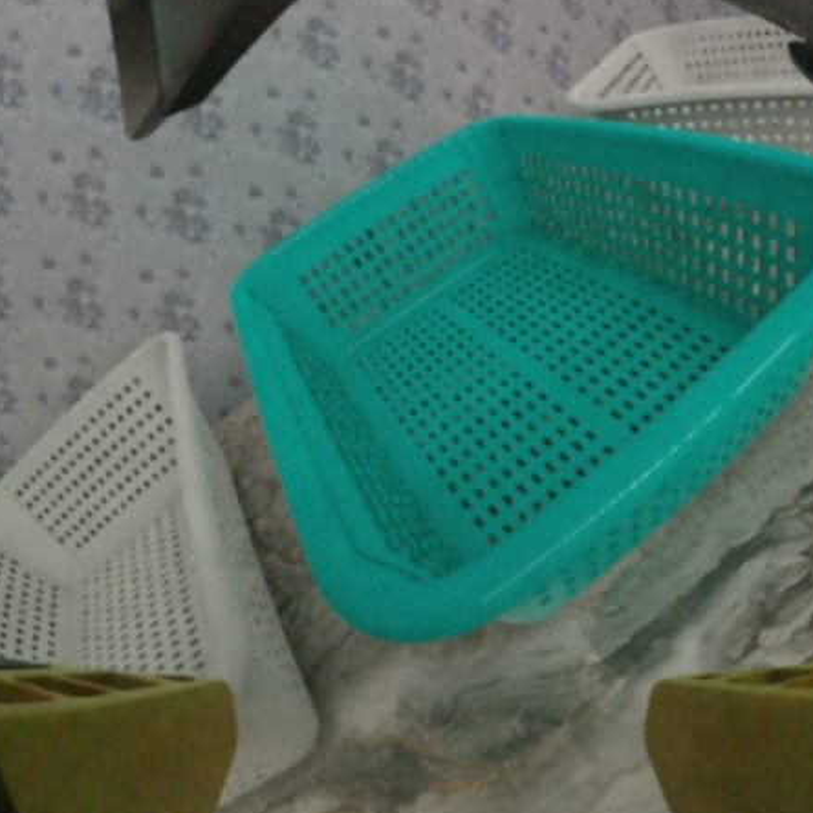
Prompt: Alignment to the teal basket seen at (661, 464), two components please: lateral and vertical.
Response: Right by 5.5 centimeters, up by 4.2 centimeters.

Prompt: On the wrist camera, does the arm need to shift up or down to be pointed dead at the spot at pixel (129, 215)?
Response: Up.

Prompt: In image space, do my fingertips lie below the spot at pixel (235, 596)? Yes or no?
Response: Yes.

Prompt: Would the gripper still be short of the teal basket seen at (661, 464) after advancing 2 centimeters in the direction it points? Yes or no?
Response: Yes.

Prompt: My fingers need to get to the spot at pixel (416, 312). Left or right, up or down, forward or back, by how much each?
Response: Left by 1.2 centimeters, up by 13.8 centimeters, forward by 34.7 centimeters.

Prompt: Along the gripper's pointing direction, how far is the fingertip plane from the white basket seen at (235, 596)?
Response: 7.6 centimeters.

